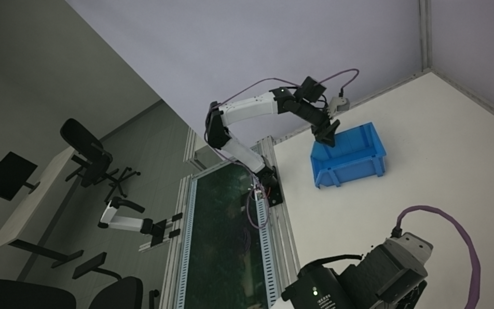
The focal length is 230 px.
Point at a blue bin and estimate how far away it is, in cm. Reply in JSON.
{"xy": [354, 152], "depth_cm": 89.0}
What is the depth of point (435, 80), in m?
0.90
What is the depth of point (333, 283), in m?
0.30
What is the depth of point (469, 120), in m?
0.75
